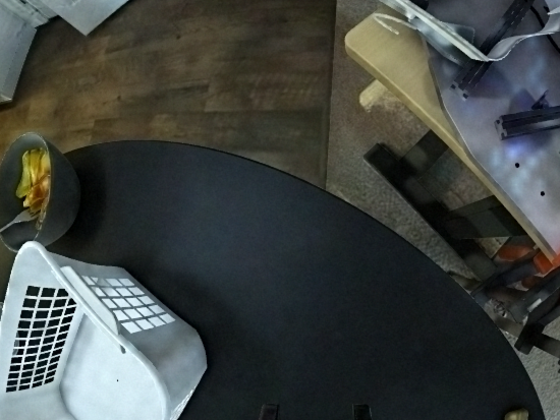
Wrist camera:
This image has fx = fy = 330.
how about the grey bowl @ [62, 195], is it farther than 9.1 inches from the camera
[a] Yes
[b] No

a

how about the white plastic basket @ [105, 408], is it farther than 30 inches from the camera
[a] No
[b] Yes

a

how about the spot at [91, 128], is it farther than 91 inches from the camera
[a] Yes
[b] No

b

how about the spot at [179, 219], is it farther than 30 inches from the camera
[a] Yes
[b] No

b

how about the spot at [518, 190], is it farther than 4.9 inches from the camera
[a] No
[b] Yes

b

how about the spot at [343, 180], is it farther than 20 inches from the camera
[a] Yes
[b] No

a

